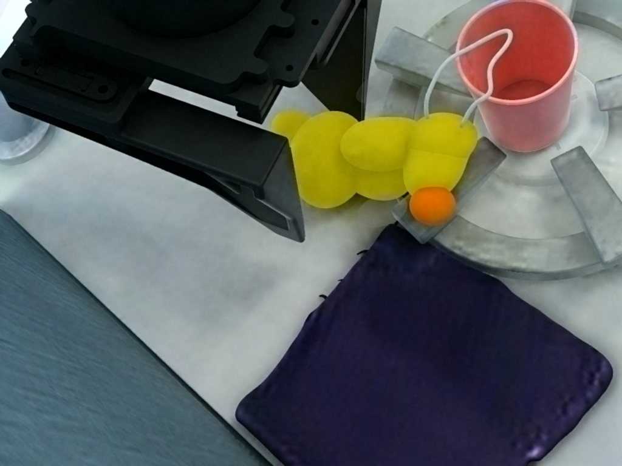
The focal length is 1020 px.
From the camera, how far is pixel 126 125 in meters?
0.335

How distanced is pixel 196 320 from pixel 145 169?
78 mm

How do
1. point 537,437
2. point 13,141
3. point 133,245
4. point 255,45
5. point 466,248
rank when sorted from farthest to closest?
point 13,141, point 133,245, point 466,248, point 537,437, point 255,45

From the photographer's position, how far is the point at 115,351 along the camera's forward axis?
356 millimetres

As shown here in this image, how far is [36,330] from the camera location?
275 millimetres

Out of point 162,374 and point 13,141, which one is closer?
point 162,374

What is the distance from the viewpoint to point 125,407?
0.276 m

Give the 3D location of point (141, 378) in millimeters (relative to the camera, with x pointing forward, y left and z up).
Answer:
(347, 58, -50)

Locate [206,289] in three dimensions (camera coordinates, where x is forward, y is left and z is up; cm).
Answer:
(43.1, 4.5, -2.4)

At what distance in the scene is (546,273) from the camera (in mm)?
388

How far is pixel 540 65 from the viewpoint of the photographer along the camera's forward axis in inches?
15.62

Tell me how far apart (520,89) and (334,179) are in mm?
84

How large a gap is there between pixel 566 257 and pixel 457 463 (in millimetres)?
88

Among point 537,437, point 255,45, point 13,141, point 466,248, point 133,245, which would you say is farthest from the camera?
point 13,141

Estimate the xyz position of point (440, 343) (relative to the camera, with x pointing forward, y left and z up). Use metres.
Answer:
(0.390, -0.050, -0.042)

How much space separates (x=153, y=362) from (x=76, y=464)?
0.748 feet

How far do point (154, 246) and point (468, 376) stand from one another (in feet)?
0.494

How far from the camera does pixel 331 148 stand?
0.400 metres

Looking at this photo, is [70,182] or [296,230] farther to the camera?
[70,182]

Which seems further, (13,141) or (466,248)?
(13,141)

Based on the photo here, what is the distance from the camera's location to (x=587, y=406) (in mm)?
368

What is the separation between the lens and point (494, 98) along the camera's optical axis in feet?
1.158

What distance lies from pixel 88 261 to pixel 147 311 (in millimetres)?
39
